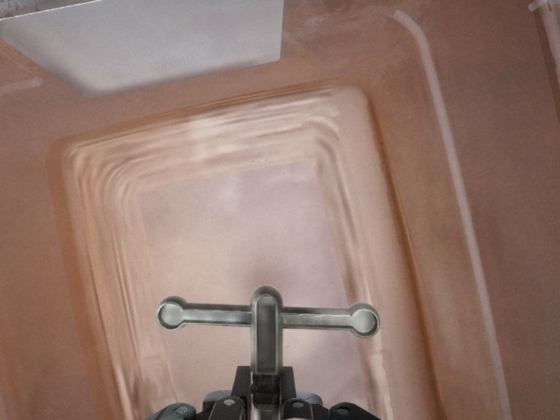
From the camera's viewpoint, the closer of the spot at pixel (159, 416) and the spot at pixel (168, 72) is the spot at pixel (159, 416).
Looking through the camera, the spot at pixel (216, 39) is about 14.7 cm away.
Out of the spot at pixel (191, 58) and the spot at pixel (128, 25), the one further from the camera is the spot at pixel (191, 58).
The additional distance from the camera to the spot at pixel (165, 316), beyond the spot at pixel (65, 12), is 6.2 cm.
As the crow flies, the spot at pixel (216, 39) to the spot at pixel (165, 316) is 13.7 cm.
